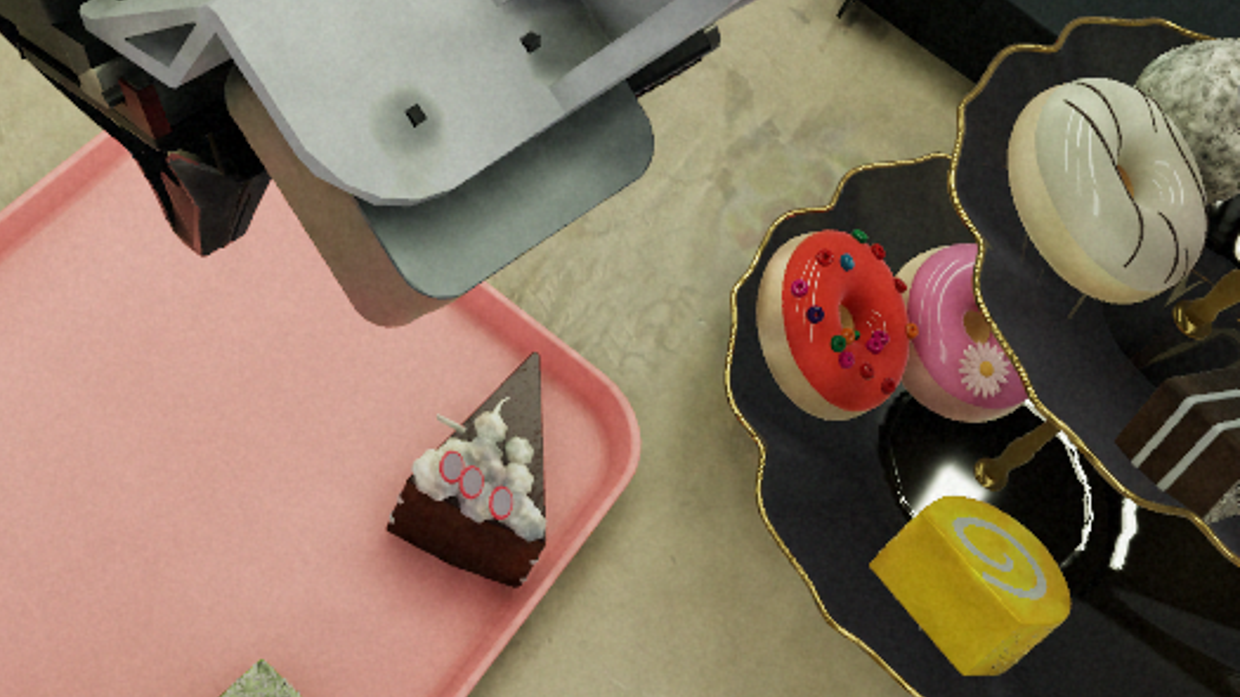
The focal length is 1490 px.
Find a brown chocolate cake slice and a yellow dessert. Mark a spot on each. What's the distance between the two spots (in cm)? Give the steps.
Brown chocolate cake slice: pixel (464, 509), depth ≈ 47.2 cm
Yellow dessert: pixel (962, 565), depth ≈ 49.8 cm
Gap across the image ≈ 16.7 cm
Depth gap = 49.8 - 47.2 = 2.6 cm
Distance = √(gap across the image² + depth gap²) = √(16.7² + 2.6²) = 16.9 cm
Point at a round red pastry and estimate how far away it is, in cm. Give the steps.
Location: (842, 343)
Edge pixels: (812, 234), (860, 415)
Apparent size = √((860 - 812)² + (415 - 234)²) = 187 px
Real size ≈ 6.7 cm
Depth = focal length · real size / apparent size = 1490 · 6.7 / 187 = 53.4 cm
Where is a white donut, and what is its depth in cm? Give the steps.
Location: (1078, 176)
Edge pixels: (1056, 86), (1158, 292)
Apparent size = √((1158 - 1056)² + (292 - 86)²) = 230 px
Real size ≈ 7.0 cm
Depth = focal length · real size / apparent size = 1490 · 7.0 / 230 = 45.3 cm
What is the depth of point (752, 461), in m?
0.553
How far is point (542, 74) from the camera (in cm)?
18.1
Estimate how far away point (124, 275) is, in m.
0.511
